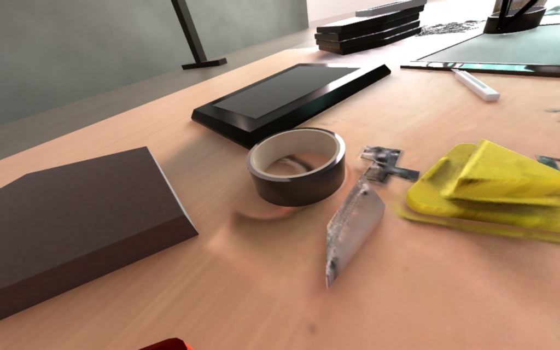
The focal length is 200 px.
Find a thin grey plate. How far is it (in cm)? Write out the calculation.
Pixel: (361, 219)
Edges: (329, 221), (362, 243)
Apparent size = √((362 − 329)² + (243 − 221)²) = 40 px
True size ≈ 2.4 cm
Depth = focal length × true size / apparent size = 200 × 2.4 / 40 = 12.0 cm
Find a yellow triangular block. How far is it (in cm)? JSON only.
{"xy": [534, 191], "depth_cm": 12.1}
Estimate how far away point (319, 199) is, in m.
0.163
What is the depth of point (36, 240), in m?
0.156
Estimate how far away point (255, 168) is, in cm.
17.1
